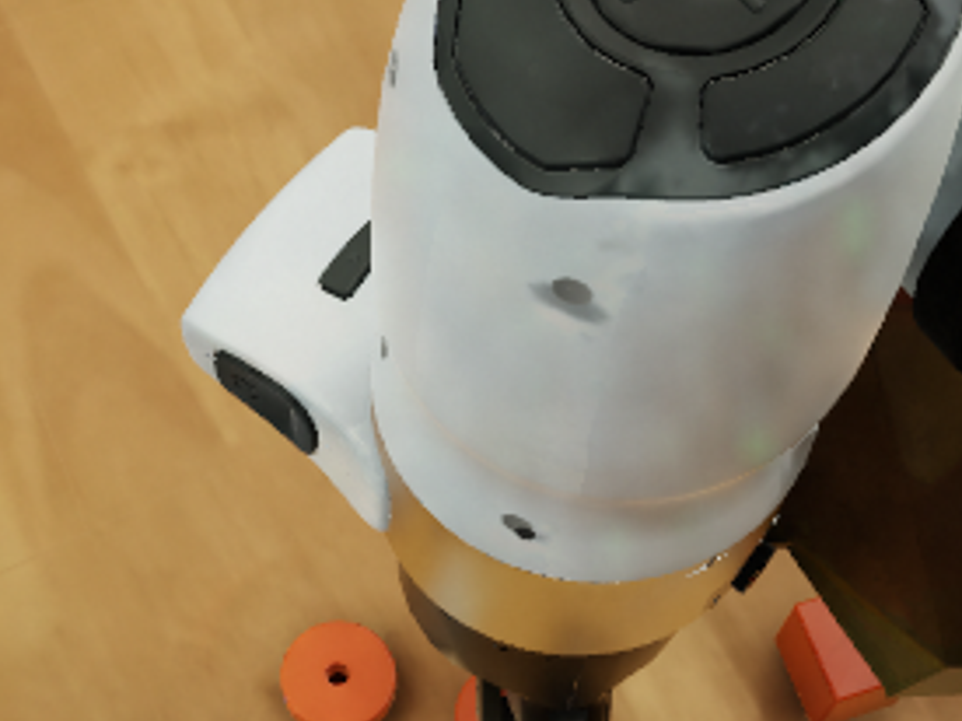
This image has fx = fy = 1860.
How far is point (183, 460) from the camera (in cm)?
63.6
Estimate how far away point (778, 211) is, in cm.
24.2
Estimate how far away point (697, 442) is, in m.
0.292
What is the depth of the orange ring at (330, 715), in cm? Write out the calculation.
Physical size ≈ 3.6 cm
Opposite edges: (280, 679), (394, 679)
Size in pixels = 394 - 280 = 114 px
Distance = focal length * physical size / size in pixels = 1860 * 3.6 / 114 = 58.7 cm
